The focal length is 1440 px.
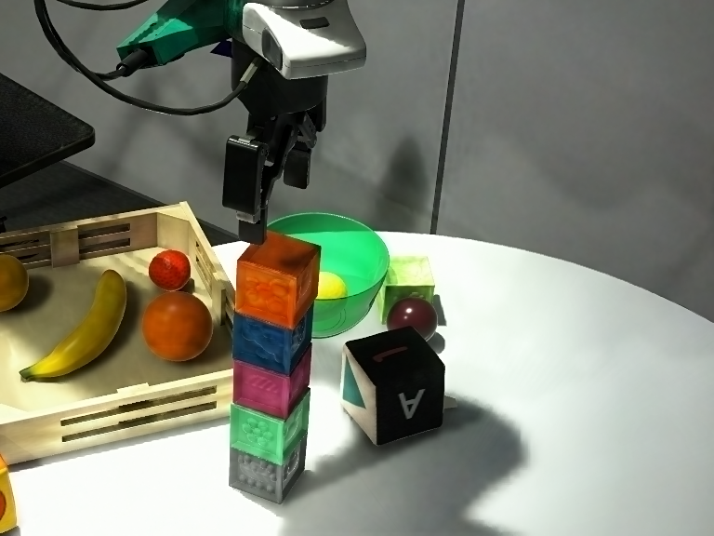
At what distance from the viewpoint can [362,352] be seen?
1.399m

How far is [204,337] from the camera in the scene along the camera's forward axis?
145.9cm

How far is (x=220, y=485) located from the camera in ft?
4.446

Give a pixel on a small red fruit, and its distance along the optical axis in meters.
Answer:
[171,266], 1.552 meters

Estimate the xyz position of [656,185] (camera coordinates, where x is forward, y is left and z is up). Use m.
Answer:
(2.343, -0.487, 0.134)

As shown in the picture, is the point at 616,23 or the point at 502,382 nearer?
the point at 502,382

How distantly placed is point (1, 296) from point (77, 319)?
0.084 m

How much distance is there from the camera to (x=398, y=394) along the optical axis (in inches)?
54.22

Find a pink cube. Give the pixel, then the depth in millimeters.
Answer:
(263, 386), 1264 millimeters

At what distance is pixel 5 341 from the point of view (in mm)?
1491

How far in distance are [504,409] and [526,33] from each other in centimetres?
101.9

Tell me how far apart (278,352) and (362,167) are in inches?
57.04

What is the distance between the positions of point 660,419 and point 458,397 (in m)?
0.207

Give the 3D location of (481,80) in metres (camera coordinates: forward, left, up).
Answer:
(2.425, -0.209, 0.315)

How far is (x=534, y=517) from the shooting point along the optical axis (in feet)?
4.428

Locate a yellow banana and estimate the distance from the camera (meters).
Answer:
(108,311), 1.488 meters

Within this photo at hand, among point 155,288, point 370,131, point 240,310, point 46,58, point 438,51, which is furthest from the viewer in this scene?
point 46,58

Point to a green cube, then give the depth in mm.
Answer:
(269,446), 1303 mm

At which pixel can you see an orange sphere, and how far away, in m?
[168,319], 1.441 m

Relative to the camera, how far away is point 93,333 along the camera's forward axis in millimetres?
1458

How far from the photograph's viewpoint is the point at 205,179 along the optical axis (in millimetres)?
2890

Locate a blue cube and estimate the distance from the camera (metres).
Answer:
(272,345), 1.231 metres

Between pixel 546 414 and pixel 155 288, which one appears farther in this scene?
pixel 155 288
